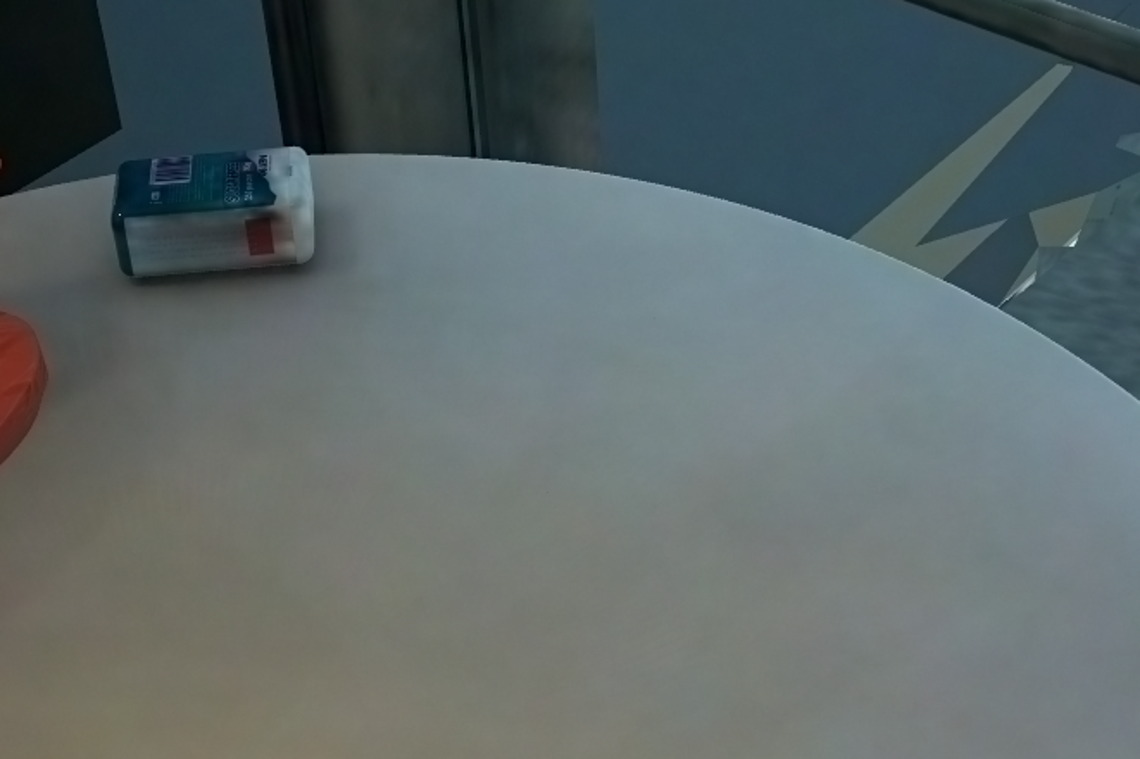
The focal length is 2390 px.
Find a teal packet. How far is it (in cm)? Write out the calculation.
Position in the image: (257, 199)
Edge pixels: (110, 220), (313, 203)
Size in the image = √((313 - 110)² + (220 - 203)²) = 204 px
True size ≈ 9.7 cm
Depth = focal length · true size / size in the image = 2390 · 9.7 / 204 = 113.6 cm
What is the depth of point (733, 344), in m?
1.093
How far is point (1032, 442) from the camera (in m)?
1.025
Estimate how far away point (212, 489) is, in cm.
103.9
